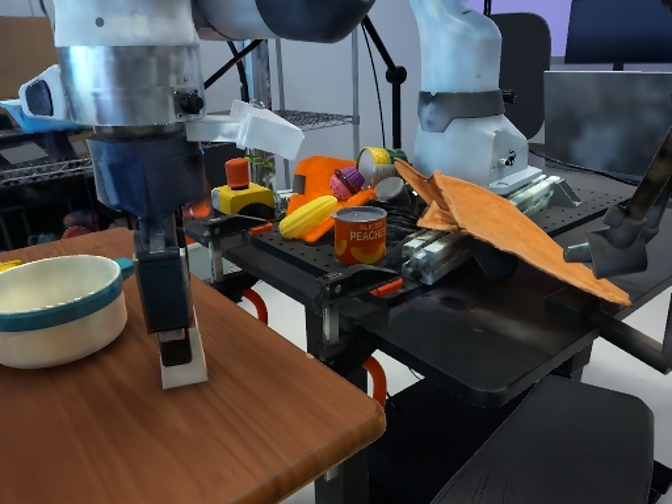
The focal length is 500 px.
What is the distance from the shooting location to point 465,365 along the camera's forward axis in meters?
0.432

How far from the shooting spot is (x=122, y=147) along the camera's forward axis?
12.47 inches

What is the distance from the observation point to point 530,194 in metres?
0.759

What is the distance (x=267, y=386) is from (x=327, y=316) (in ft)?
0.393

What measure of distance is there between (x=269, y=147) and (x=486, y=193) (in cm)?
36.1

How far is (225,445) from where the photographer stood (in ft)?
1.132

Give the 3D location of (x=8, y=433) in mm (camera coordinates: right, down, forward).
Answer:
(-237, 131, 361)

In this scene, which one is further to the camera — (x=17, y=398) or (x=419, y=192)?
(x=419, y=192)

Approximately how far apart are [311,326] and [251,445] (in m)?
0.374

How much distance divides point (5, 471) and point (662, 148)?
0.510 meters

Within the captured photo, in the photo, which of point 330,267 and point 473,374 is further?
point 330,267

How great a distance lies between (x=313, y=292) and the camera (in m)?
0.574

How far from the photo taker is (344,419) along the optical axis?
367 millimetres

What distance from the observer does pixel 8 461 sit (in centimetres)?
33.6

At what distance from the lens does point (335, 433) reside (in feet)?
1.159

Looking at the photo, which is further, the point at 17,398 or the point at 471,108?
the point at 471,108

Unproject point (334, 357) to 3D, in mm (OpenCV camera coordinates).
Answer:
(-2, 108, 513)
